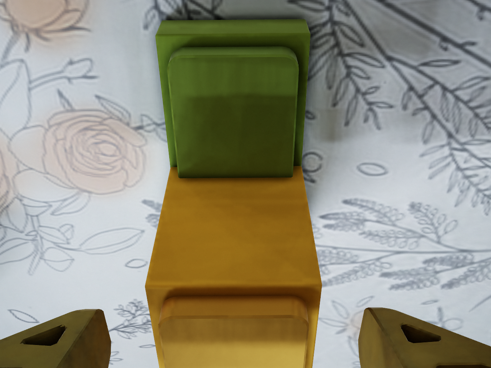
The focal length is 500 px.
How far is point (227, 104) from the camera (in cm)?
10.5
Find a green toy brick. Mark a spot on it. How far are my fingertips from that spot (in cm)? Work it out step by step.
Where the fingertips would meet: at (235, 324), depth ≈ 10.4 cm
Green toy brick: at (236, 111), depth ≈ 10.6 cm
Forward = object depth - fingertip depth = 10.6 - 10.4 = 0.2 cm
Right of the fingertips ≈ 0.0 cm
Down from the fingertips ≈ -4.5 cm
Total distance = √(forward² + right² + down²) = √(0.2² + 0.0² + (-4.5)²) = 4.5 cm
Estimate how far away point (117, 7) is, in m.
0.107
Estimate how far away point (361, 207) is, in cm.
14.0
